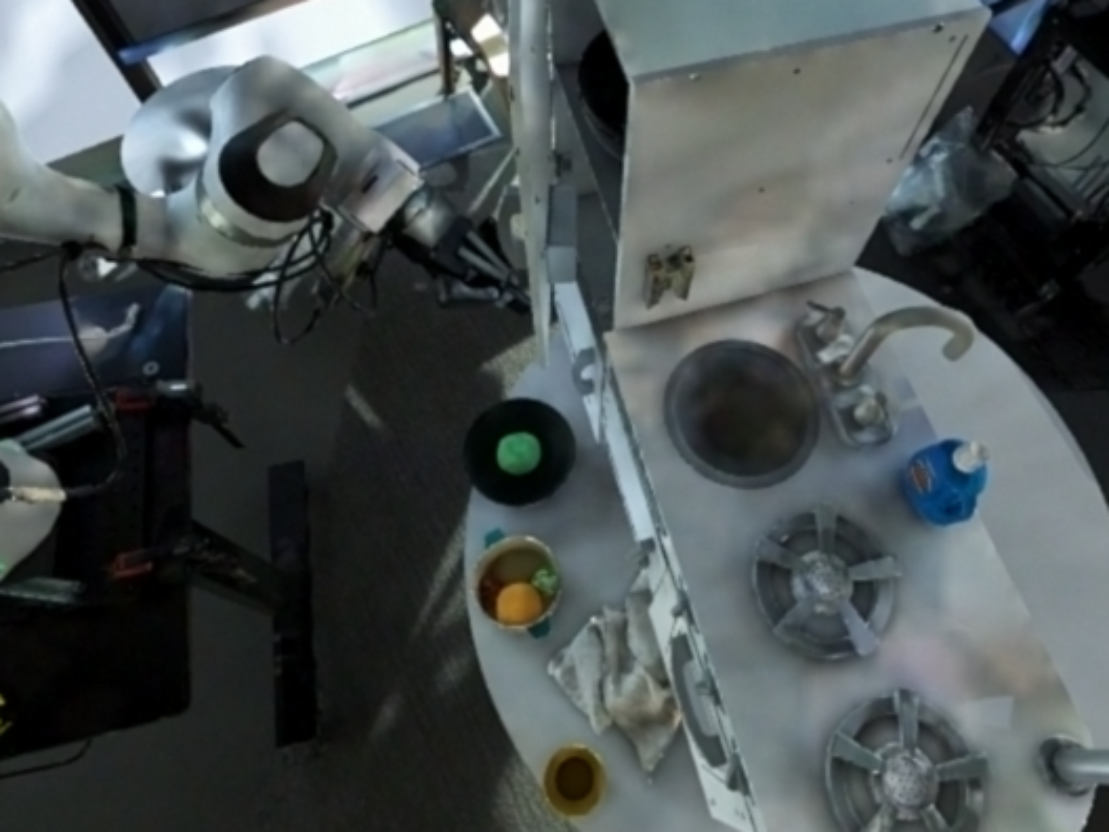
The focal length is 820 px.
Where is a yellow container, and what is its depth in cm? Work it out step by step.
Pixel: (570, 784)
Edge pixels: (542, 781), (604, 781)
Apparent size = 604 - 542 = 62 px
True size ~ 7.9 cm
Depth = focal length * true size / apparent size = 820 * 7.9 / 62 = 104.5 cm
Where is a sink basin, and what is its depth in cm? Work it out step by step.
Pixel: (757, 404)
Edge pixels: (664, 413), (819, 413)
Apparent size = 819 - 664 = 155 px
True size ~ 16.3 cm
Depth = focal length * true size / apparent size = 820 * 16.3 / 155 = 86.2 cm
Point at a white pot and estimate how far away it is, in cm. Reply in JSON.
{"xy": [530, 562], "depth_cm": 120.5}
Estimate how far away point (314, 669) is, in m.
1.704
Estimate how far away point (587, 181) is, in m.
1.064
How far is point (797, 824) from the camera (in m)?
0.679
